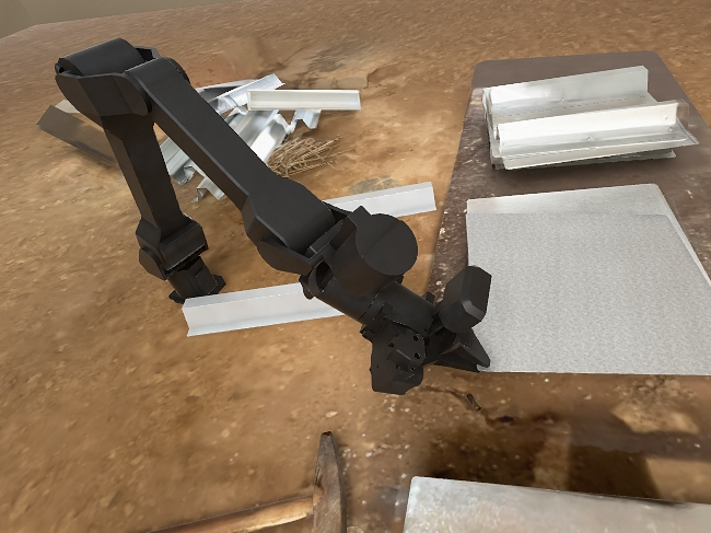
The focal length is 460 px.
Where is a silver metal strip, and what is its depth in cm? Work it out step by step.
Location: (340, 101)
Opposite edges: (247, 100), (361, 100)
Size in pixels = 361 − 247 = 114 px
Real size ≈ 29.5 cm
Depth = focal length × real size / size in pixels = 460 × 29.5 / 114 = 119.0 cm
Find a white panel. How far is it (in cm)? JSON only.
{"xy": [537, 287], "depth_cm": 60.6}
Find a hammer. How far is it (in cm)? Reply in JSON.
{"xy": [331, 513], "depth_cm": 45.3}
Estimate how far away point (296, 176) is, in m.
1.02
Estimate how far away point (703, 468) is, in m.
0.47
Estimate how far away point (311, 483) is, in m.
0.51
